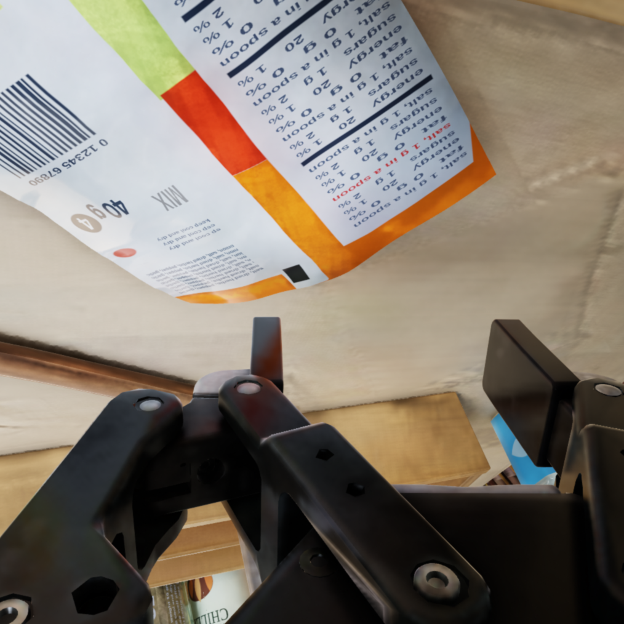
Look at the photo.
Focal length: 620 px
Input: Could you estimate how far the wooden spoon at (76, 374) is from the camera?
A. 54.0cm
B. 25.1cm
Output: B. 25.1cm
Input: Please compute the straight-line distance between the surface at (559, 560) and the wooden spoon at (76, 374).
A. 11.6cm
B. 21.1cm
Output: B. 21.1cm
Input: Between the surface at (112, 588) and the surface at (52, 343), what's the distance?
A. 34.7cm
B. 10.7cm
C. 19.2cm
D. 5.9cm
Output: C. 19.2cm
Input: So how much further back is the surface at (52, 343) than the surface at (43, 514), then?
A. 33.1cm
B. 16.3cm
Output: B. 16.3cm
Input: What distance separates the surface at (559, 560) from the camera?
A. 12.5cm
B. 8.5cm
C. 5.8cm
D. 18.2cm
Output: B. 8.5cm
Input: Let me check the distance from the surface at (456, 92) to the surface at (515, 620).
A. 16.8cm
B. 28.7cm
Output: A. 16.8cm
